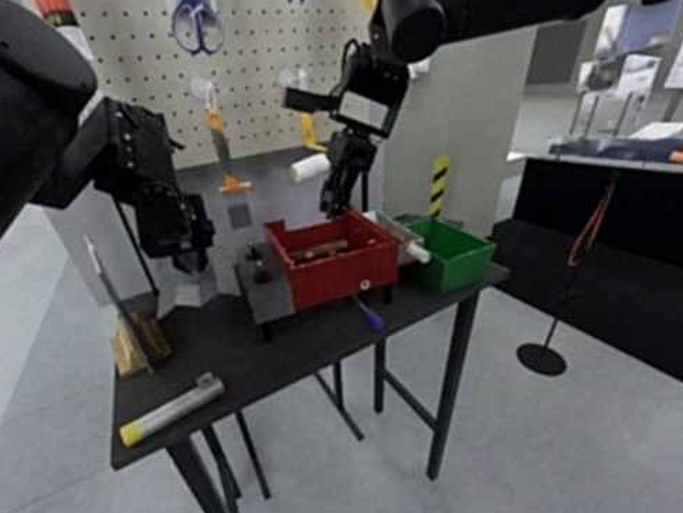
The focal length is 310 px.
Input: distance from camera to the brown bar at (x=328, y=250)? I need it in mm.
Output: 613
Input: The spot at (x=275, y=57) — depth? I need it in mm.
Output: 609
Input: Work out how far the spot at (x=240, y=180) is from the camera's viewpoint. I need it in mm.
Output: 698
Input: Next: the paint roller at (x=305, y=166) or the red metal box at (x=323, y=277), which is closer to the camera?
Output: red metal box
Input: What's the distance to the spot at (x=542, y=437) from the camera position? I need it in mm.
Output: 1230
